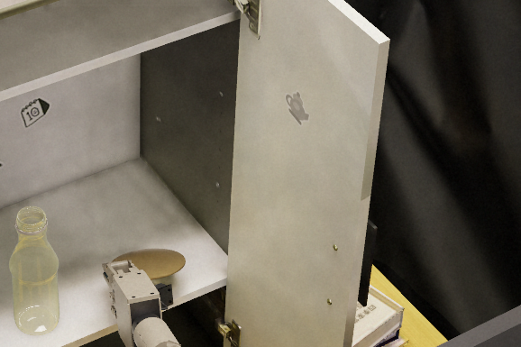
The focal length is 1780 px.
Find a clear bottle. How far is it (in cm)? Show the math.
Pixel: (32, 320)
Endpoints: (10, 271), (57, 270)
Apparent size = √((57 − 10)² + (271 − 270)²) = 47 px
Real size ≈ 5.8 cm
Distance = focal length × real size / apparent size = 1780 × 5.8 / 47 = 219.7 cm
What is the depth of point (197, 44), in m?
2.26
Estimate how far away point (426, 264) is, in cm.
318.2
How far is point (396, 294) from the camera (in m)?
2.80
